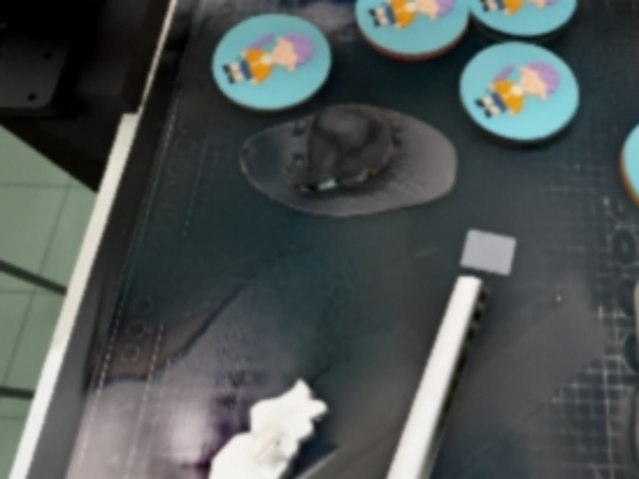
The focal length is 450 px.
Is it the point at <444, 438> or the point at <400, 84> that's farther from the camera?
point at <400, 84>

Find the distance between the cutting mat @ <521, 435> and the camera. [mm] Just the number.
254

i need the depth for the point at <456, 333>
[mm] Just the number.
272

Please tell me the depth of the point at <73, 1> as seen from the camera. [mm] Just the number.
481

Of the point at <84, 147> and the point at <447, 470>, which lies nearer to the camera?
point at <447, 470>

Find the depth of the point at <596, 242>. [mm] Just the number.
293

